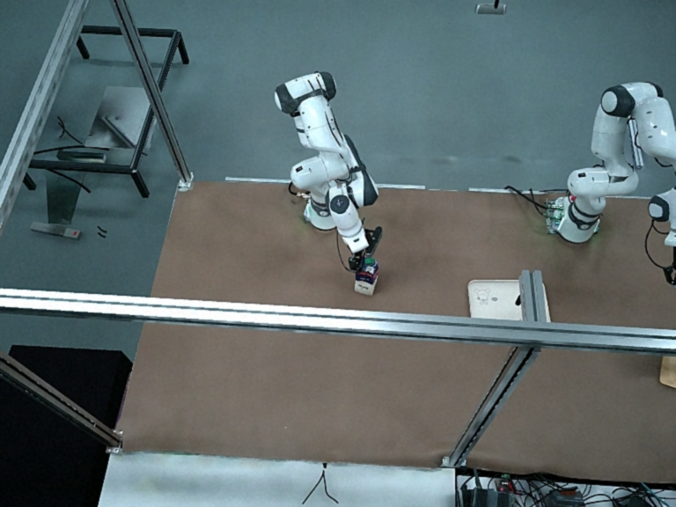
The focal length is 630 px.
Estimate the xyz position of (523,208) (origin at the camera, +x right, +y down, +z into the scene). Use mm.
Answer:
(808, -198, 2748)

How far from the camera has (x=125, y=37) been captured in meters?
2.130

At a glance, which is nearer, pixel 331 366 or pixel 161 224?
pixel 331 366

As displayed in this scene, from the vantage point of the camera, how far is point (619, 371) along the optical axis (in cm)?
237.9

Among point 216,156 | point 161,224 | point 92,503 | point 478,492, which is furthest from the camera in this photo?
point 216,156

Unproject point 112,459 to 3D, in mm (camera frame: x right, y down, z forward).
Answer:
(-819, 749, 2287)

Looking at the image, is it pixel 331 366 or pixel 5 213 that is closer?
pixel 5 213

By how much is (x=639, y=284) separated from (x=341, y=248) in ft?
4.011

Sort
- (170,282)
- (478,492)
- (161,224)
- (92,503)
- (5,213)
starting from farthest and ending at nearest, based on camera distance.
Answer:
1. (161,224)
2. (170,282)
3. (92,503)
4. (478,492)
5. (5,213)

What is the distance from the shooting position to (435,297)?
2.550 meters

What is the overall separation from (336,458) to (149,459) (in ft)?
2.233

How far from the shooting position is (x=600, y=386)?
2.351m

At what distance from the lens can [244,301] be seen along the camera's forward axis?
256.2 cm

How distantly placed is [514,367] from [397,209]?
59.02 inches

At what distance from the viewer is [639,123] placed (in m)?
2.102

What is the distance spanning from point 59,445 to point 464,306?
1.637 meters

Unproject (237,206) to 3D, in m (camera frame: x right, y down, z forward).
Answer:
(-0.446, -0.209, 2.792)

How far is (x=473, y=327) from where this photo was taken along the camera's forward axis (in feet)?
4.087

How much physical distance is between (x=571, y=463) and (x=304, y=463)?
0.942m

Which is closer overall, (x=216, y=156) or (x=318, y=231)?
(x=318, y=231)

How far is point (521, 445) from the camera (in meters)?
2.254

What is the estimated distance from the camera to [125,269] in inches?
137.82

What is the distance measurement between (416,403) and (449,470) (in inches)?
10.14
